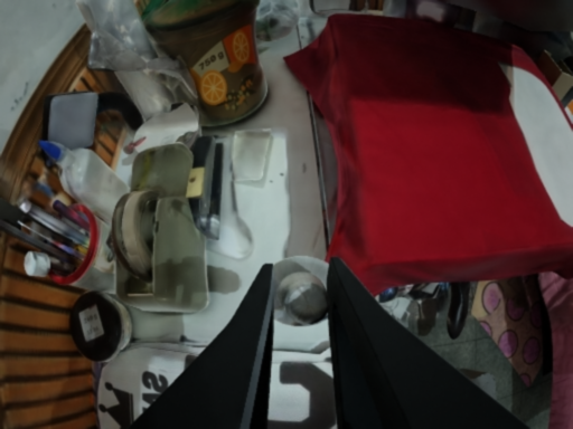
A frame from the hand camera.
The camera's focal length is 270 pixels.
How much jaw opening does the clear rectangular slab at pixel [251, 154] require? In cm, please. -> 4.7
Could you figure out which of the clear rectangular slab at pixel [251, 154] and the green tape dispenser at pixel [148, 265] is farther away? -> clear rectangular slab
